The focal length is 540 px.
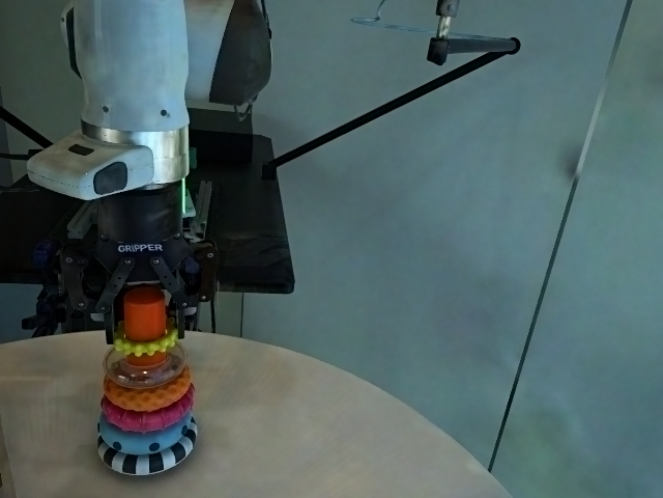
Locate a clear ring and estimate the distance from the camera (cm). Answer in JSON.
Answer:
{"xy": [120, 367], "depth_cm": 53.5}

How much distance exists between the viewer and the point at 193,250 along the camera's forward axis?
52.8 centimetres

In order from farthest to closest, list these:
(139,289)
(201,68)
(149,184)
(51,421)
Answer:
(51,421), (139,289), (201,68), (149,184)

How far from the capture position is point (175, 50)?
1.391 feet

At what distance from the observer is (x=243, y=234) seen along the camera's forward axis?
1.146m

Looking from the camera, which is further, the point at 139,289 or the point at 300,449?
the point at 300,449

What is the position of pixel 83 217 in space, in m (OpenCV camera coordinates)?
(-0.477, -0.061, 1.033)

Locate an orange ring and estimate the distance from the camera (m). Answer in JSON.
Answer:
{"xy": [144, 396], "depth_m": 0.537}

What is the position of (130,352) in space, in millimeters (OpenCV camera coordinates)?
(-199, 102, 530)

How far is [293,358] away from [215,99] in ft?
1.335

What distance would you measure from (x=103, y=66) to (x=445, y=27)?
55.2 cm

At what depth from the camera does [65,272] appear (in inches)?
19.33

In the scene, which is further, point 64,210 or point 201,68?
point 64,210

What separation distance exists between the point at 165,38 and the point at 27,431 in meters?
0.472

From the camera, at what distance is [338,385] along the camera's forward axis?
747 millimetres

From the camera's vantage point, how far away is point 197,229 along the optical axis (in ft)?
3.481

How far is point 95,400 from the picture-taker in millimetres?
668

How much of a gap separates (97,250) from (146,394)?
153mm

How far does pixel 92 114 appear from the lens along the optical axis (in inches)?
16.86

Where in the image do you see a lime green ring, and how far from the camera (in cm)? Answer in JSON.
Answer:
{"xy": [171, 329], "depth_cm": 55.9}
